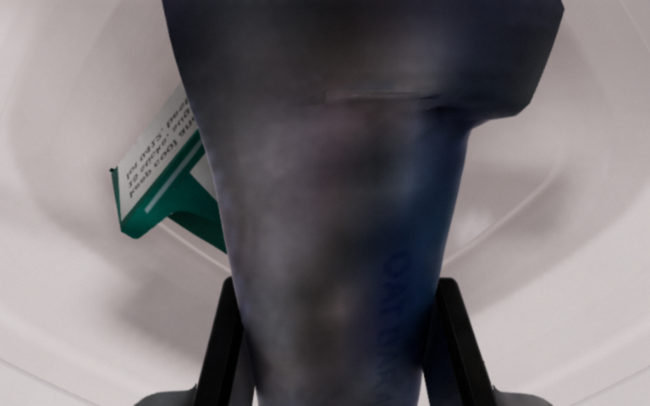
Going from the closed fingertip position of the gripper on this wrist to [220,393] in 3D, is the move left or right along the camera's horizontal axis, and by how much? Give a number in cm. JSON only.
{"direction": "left", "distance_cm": 2.1}

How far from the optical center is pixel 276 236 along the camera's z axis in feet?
0.234

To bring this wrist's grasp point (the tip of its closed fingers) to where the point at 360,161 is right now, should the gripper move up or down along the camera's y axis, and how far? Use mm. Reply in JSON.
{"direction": "up", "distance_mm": 29}

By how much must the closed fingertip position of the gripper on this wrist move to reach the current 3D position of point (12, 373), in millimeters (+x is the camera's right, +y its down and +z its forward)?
(-146, 55, 98)

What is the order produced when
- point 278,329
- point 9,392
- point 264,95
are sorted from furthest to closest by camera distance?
1. point 9,392
2. point 278,329
3. point 264,95

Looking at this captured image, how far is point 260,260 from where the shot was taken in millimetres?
75

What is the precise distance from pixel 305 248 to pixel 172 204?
53mm

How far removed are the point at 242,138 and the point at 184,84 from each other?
0.033 ft

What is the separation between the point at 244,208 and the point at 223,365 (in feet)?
0.108

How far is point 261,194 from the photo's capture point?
66mm

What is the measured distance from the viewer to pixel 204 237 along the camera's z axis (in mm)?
141

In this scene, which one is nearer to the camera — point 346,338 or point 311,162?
point 311,162

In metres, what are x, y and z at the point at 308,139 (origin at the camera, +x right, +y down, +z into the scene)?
(-0.002, -0.009, 0.063)

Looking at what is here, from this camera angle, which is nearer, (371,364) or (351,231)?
(351,231)

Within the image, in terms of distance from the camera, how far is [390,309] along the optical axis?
8.8cm

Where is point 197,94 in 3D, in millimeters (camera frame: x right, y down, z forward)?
(-17, -14, 60)

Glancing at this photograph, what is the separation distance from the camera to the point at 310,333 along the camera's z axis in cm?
8.6

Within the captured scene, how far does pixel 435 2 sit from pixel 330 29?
13 millimetres

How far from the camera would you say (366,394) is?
10.2cm

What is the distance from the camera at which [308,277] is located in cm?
7.8

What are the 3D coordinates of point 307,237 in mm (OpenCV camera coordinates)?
(-3, 5, 72)

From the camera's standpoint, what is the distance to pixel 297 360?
9.1cm

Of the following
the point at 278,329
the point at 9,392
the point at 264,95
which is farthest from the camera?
the point at 9,392

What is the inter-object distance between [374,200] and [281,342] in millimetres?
36

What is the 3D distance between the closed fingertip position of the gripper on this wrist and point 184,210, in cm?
4.4

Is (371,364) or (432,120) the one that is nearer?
(432,120)
